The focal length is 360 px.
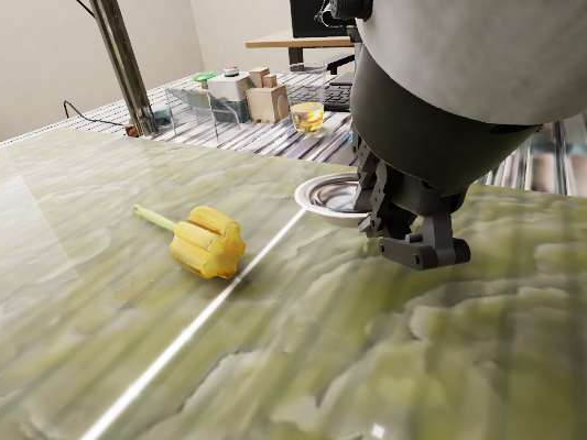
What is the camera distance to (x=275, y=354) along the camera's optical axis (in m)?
0.253

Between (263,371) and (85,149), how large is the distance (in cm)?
60.2

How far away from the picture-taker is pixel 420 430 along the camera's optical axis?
0.204 metres

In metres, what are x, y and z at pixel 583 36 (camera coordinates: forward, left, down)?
(0.075, -0.060, -0.038)

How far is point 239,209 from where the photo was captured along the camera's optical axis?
1.391ft

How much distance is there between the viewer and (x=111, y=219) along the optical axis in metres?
0.433

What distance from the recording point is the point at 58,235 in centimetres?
41.3

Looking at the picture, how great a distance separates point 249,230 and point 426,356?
21.5 centimetres

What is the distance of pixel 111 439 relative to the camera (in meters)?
0.214

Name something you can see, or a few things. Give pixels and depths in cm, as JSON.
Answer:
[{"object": "clear cup", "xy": [301, 98], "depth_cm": 57.1}, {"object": "clear acrylic stand", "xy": [209, 120], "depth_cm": 59.6}, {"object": "large wooden block", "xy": [260, 107], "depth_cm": 66.5}]

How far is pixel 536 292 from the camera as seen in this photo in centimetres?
27.9

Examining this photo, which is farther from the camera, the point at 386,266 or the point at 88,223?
the point at 88,223

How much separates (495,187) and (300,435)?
34.5 cm

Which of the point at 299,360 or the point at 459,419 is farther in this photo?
the point at 299,360

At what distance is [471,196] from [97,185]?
501 millimetres

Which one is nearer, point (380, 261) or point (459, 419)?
point (459, 419)

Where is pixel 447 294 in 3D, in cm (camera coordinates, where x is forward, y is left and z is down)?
(28.5, -12.2, 5.9)

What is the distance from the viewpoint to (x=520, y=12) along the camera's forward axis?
0.244ft
